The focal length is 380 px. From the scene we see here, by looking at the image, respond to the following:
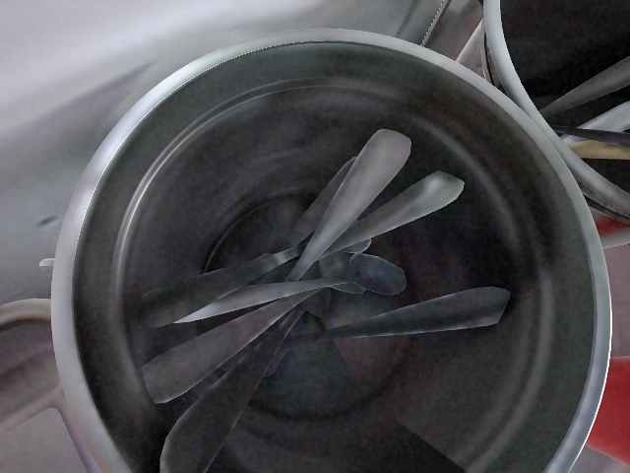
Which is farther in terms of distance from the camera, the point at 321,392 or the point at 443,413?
the point at 321,392

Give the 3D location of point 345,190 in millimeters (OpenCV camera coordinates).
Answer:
(14, -21, 173)

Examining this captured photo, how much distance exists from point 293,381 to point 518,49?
0.252 metres

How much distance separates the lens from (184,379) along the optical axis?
0.123 metres

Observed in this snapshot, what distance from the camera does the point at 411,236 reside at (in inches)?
8.79

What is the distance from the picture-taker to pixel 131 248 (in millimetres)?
124

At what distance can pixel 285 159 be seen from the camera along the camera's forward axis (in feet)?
0.633

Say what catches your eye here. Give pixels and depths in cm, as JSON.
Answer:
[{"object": "cutlery", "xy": [388, 146], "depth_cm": 16.4}]

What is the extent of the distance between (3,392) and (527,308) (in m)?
0.271

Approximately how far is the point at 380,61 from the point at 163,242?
0.354 feet

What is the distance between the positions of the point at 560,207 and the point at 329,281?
0.108 metres

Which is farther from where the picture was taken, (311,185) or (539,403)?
(311,185)

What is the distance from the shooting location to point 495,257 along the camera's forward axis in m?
0.156

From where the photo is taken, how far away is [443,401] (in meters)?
0.159

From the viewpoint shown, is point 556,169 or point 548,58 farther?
point 548,58

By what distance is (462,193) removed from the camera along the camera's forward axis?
0.163m

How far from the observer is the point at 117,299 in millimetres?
115

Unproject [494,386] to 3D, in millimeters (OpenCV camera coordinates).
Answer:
(65, 54, 136)
